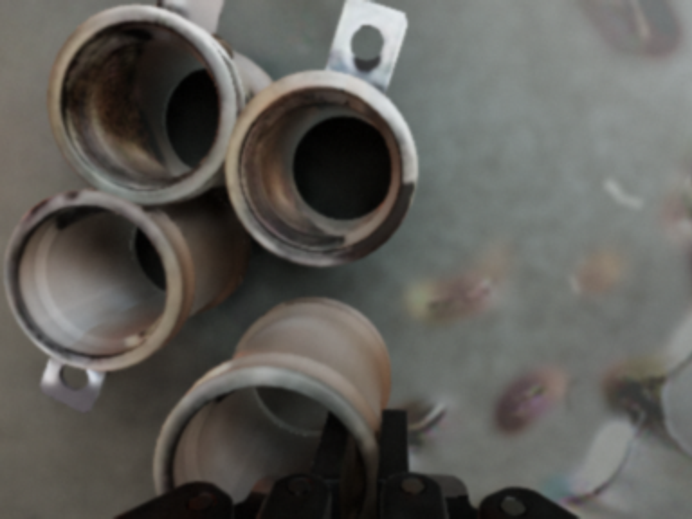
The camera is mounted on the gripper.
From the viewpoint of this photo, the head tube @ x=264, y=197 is 181 mm away.
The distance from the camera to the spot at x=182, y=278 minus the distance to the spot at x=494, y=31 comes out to -47 mm.
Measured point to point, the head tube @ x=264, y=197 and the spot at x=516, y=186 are 112 mm apart.
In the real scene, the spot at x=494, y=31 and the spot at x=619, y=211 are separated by 89 mm, point to point.
